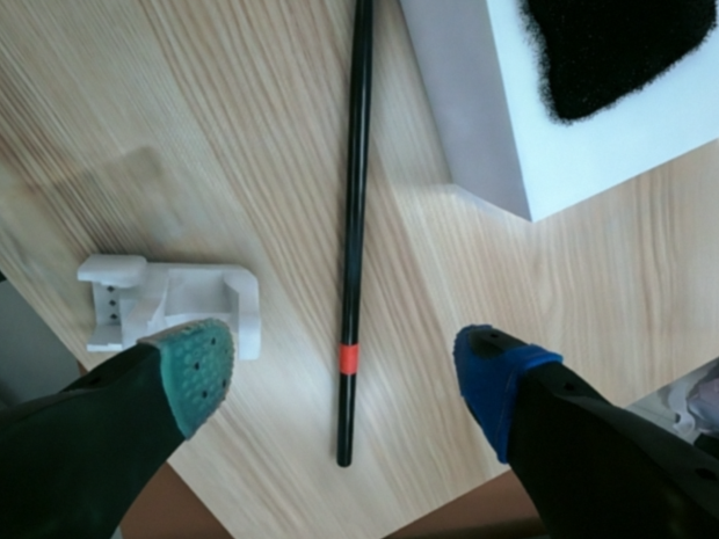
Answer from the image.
[INFO] foreground pick, the black fur cloth at 587,81 vs the black rod at 362,63: The black fur cloth.
[INFO] true distance point 689,144 to the black rod at 362,63: 15 centimeters.
[INFO] farther-by point 658,380 vs the white box at 487,114: 19 centimeters.
[INFO] measured distance the black fur cloth at 587,81 to the white box at 487,114: 4 centimeters.
[INFO] point 658,380–point 296,436 distance: 32 centimeters.
[INFO] point 296,436 z-depth: 28 centimeters.
[INFO] viewer distance to point 46,443: 7 centimeters.
